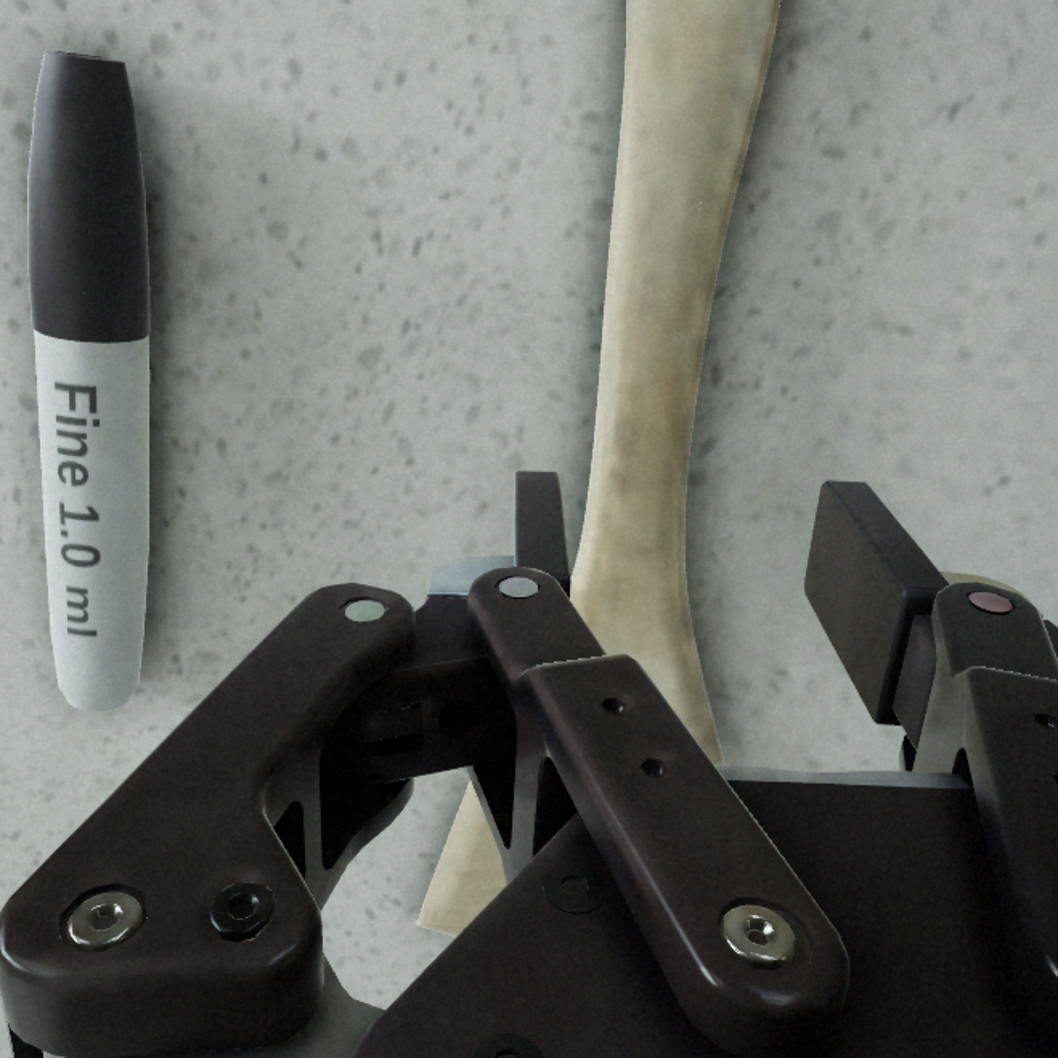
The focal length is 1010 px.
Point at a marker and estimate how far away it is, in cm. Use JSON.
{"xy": [84, 578], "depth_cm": 21.3}
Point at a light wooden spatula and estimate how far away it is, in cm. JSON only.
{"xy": [633, 546], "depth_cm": 21.2}
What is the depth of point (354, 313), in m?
0.210
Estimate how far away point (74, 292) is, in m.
0.190
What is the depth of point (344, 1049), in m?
0.075
